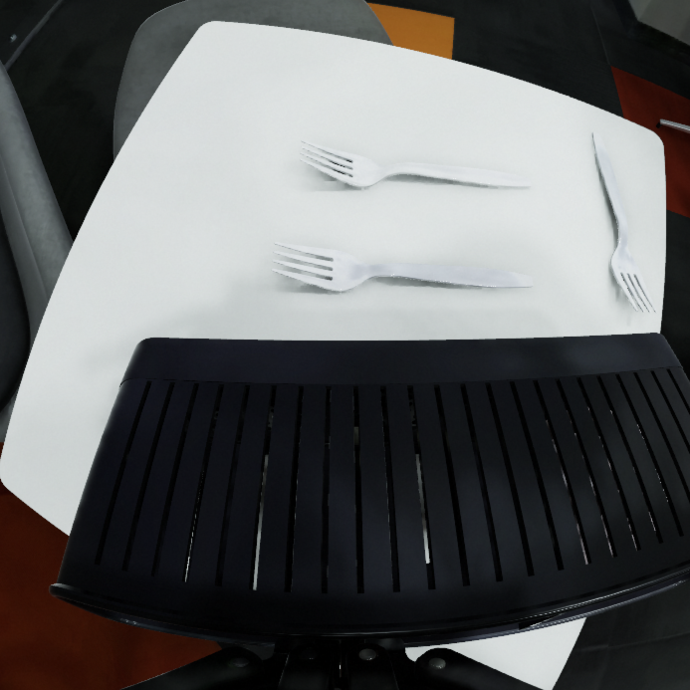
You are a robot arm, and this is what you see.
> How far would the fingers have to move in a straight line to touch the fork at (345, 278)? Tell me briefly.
The fork at (345, 278) is located 17.5 centimeters from the end effector's fingertips.
